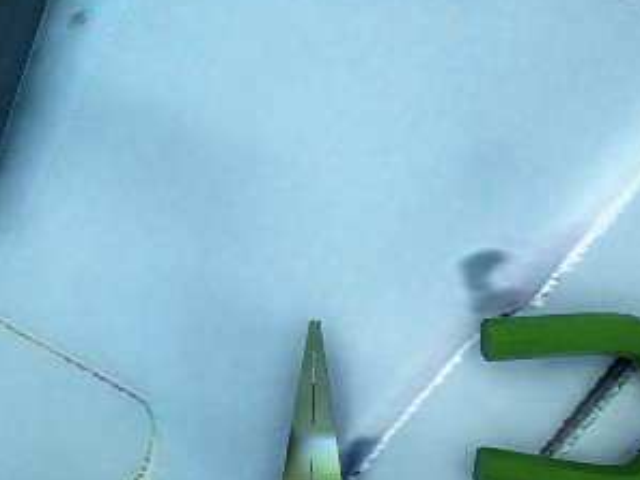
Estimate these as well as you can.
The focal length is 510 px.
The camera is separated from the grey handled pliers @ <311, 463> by 10.2 centimeters.
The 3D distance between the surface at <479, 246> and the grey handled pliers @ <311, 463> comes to 6.0 centimeters.
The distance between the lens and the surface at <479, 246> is 11.5 centimeters.
